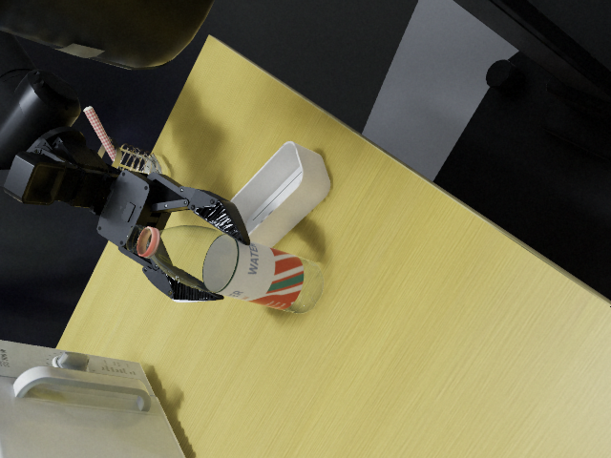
**Question:** Say which is more distant from the camera: the clear water bottle at (258, 283) or the white rectangular container at (259, 204).
**Answer:** the white rectangular container

**Question:** Could you estimate how far the silver wire basket at (155, 160) is from the camera?
**Answer:** 1177 mm

**Question:** Measure the white rectangular container at (259, 204) to the spot at pixel (144, 389), straight line.
**Answer:** 284 mm

